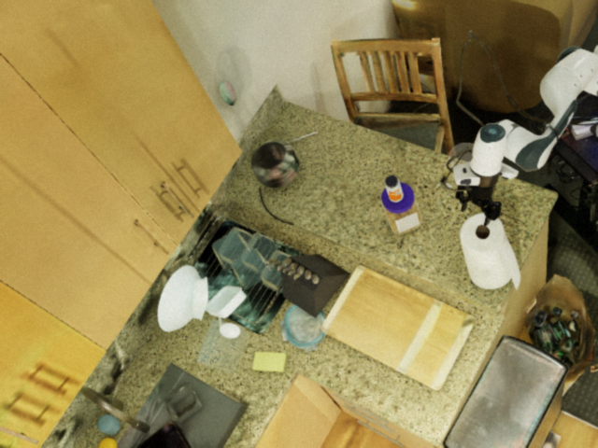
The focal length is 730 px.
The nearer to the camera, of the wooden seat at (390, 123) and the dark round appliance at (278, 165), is the dark round appliance.
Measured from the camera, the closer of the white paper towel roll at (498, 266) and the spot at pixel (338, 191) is the white paper towel roll at (498, 266).
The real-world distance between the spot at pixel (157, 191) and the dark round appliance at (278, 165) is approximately 0.76m.
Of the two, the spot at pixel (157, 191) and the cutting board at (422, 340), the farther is the cutting board at (422, 340).
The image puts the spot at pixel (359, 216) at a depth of 2.75m.
